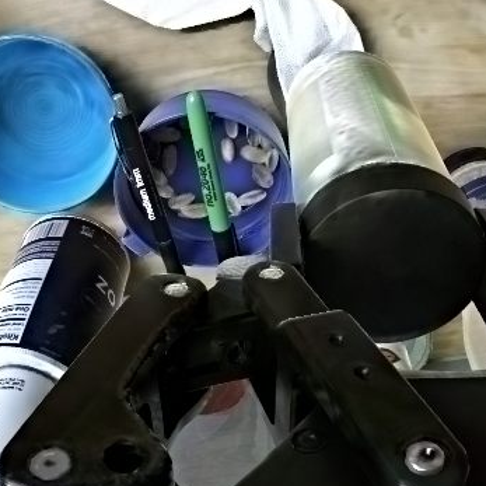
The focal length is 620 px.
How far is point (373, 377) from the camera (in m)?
0.09
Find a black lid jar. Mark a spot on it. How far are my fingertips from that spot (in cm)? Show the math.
Where the fingertips would meet: at (379, 231), depth ≈ 16.8 cm
Black lid jar: at (352, 104), depth ≈ 17.7 cm
Forward = object depth − fingertip depth = 17.7 − 16.8 = 0.9 cm
Right of the fingertips ≈ -0.6 cm
Down from the fingertips ≈ -3.9 cm
Total distance = √(forward² + right² + down²) = √(0.9² + (-0.6)² + (-3.9)²) = 4.0 cm
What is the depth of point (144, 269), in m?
0.45
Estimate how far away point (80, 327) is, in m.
0.35
